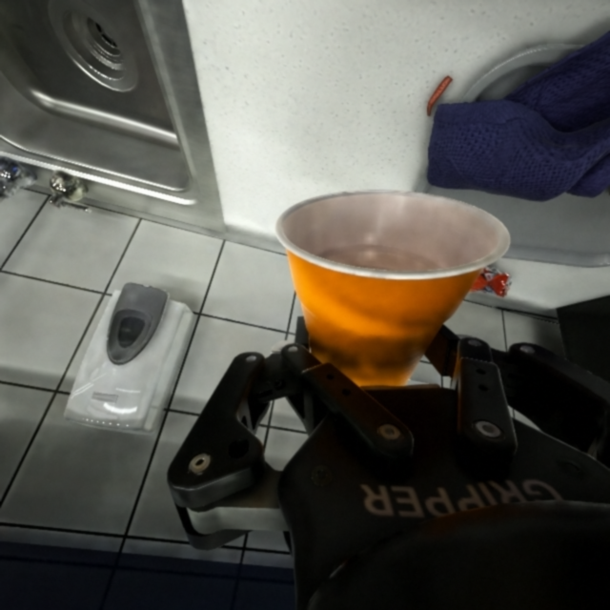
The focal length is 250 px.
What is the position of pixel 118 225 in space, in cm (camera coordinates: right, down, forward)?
(-44.1, -18.8, 58.4)

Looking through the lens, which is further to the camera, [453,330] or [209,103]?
[453,330]

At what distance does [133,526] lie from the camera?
1.394 ft

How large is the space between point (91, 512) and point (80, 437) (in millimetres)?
124

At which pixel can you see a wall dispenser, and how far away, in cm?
[142,304], 43.4 cm

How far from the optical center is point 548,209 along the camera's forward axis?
38.2 cm

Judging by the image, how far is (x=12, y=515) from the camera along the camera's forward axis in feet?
1.317

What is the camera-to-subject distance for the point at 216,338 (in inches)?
21.50

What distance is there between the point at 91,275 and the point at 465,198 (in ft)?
2.436

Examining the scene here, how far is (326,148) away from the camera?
0.354 m

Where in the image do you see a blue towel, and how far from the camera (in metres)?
(544, 112), 0.264 metres

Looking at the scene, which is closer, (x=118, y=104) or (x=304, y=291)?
(x=304, y=291)

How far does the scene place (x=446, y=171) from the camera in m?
0.309

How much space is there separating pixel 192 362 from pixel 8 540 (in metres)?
0.367

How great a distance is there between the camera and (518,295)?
2.104 ft

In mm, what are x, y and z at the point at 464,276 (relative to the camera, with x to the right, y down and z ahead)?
(52, -9, 80)

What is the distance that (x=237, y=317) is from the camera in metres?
0.569

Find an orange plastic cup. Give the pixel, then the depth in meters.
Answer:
(345,269), 0.075 meters

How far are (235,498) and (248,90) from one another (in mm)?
396

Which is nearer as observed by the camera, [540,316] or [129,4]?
[129,4]
